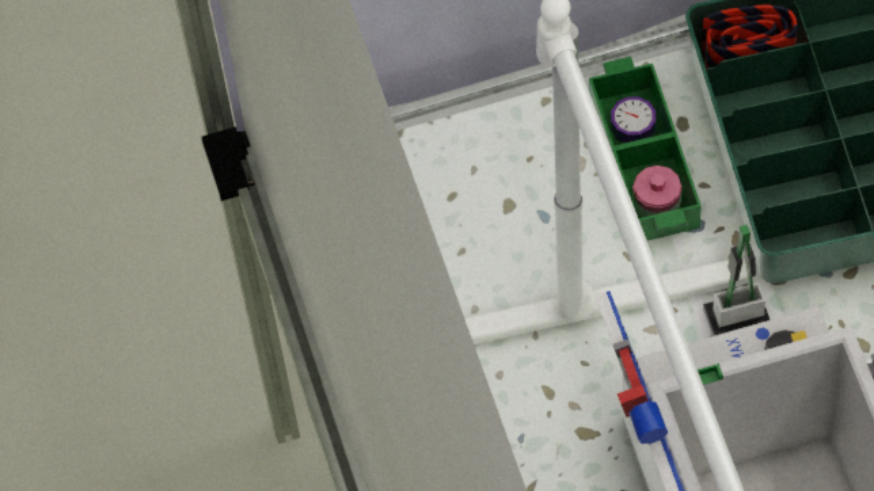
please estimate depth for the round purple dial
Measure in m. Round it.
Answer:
3.1 metres.
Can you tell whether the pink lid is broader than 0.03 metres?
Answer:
Yes.
